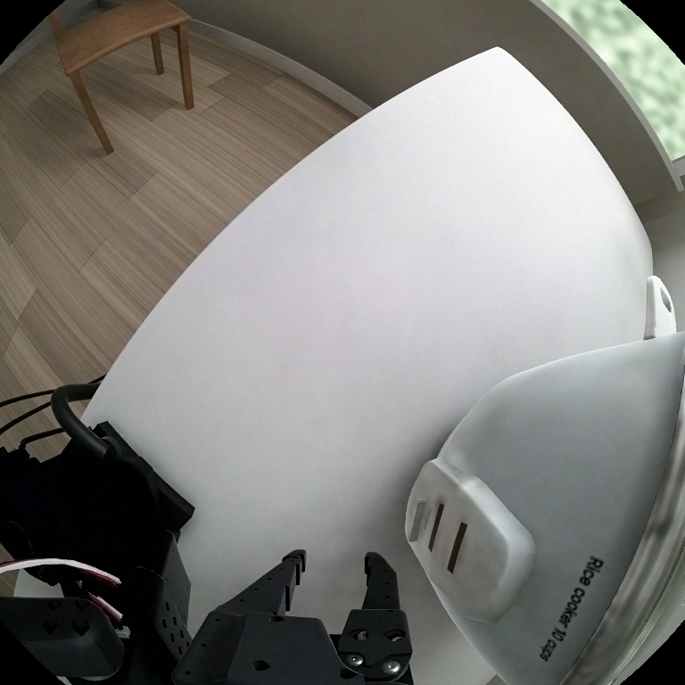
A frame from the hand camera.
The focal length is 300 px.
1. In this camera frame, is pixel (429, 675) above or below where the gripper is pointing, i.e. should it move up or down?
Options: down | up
down
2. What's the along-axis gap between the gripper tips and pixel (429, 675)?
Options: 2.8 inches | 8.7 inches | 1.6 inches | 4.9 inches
2.8 inches
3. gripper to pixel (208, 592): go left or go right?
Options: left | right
left
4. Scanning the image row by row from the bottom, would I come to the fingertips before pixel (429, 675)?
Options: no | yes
no
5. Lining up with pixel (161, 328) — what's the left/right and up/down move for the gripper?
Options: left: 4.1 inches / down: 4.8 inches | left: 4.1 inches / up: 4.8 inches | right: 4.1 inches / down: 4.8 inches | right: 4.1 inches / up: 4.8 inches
left: 4.1 inches / up: 4.8 inches
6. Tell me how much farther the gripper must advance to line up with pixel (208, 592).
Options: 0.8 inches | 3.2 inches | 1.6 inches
0.8 inches
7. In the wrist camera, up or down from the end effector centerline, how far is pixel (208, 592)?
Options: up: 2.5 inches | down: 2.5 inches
down: 2.5 inches
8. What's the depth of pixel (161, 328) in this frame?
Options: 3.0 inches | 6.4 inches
6.4 inches
